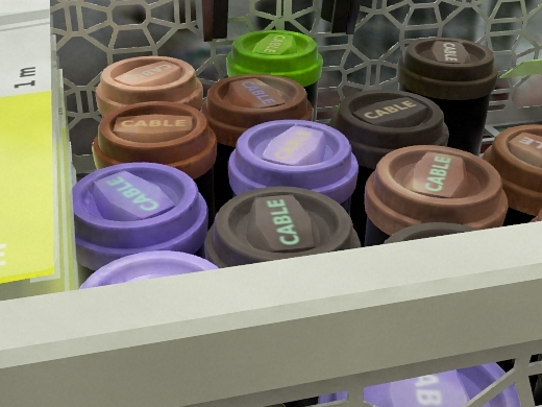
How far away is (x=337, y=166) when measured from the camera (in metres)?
0.266

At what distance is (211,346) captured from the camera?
0.092 m

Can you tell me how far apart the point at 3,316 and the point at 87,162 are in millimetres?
324

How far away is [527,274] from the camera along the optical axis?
101 mm

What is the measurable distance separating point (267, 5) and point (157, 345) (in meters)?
0.364

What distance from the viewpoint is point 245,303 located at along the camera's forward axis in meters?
0.094

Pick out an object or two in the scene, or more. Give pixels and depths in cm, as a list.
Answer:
- white basket (134, 334): 8.9 cm

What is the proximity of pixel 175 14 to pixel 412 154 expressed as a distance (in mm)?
166

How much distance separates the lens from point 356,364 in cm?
10.0

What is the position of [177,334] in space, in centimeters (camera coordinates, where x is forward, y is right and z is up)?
(9.0, -1.2, -1.6)

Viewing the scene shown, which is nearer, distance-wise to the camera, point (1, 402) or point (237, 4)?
point (1, 402)

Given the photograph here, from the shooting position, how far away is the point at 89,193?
0.818 ft

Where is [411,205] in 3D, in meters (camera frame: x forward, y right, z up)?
(0.246, 0.048, -0.001)

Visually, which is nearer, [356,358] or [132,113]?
[356,358]

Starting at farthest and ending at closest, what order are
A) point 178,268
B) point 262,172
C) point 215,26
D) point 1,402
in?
1. point 215,26
2. point 262,172
3. point 178,268
4. point 1,402

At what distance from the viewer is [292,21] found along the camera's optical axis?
0.394 meters

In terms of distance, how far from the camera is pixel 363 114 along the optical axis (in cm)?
30.3

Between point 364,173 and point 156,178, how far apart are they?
0.090 metres
